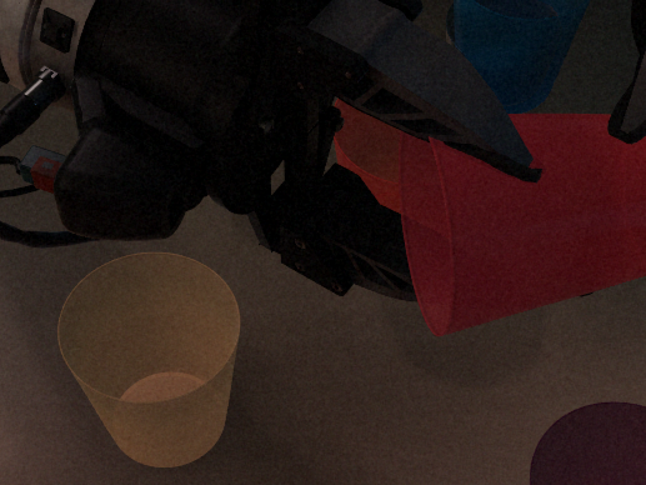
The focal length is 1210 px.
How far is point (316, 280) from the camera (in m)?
0.481
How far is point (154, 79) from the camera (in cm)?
42.2
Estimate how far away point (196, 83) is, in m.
0.416
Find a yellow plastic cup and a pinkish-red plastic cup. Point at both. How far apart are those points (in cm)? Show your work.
Yellow plastic cup: pixel (113, 329), depth ≈ 56.3 cm
Pinkish-red plastic cup: pixel (452, 211), depth ≈ 38.0 cm
Gap in the image plane ≈ 14.5 cm
Depth gap = 56.3 − 38.0 = 18.3 cm
Total distance = √(gap in the image plane² + depth gap²) = √(14.5² + 18.3²) = 23.3 cm
